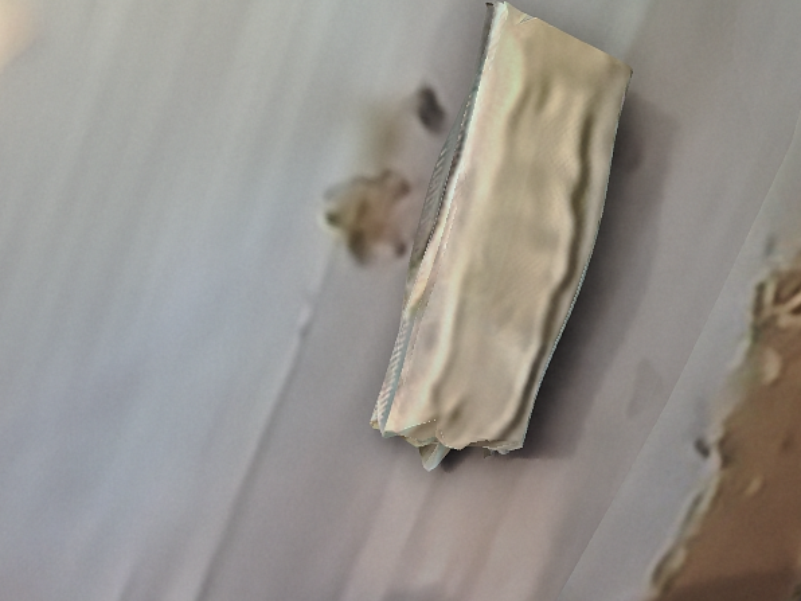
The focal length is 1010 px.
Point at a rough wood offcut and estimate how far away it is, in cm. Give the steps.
Position in the image: (503, 336)
Edge pixels: (432, 469), (568, 33)
Apparent size = √((568 − 432)² + (469 − 33)²) = 457 px
Real size ≈ 6.1 cm
Distance from the camera = focal length × real size / apparent size = 1010 × 6.1 / 457 = 13.5 cm
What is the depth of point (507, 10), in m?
0.122
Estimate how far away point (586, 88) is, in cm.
12.4
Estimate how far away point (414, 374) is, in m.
0.131
